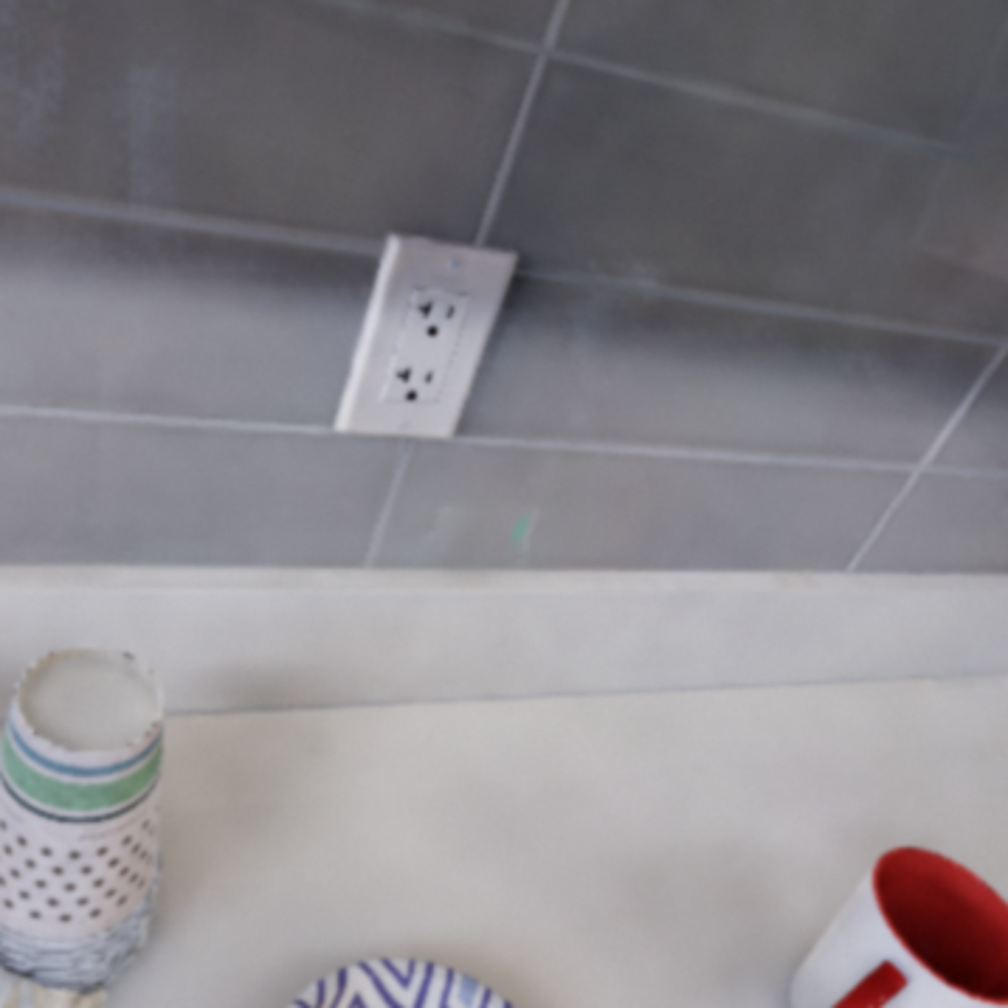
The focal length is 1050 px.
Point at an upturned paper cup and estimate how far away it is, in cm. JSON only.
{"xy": [97, 781], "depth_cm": 41.4}
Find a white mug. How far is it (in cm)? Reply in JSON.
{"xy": [944, 967], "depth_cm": 59.1}
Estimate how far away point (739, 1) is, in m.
0.48
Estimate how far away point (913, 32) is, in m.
0.52
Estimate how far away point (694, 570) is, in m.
0.74
